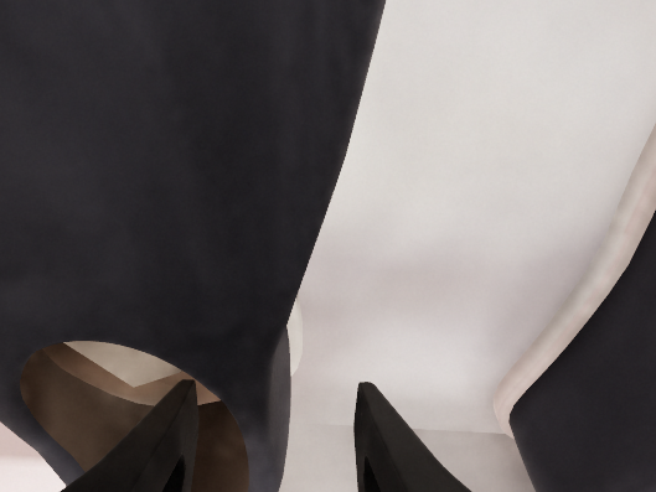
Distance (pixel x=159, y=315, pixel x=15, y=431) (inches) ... 2.2
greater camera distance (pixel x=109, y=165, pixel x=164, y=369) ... pixel x=164, y=369
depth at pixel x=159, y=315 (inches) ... 2.5
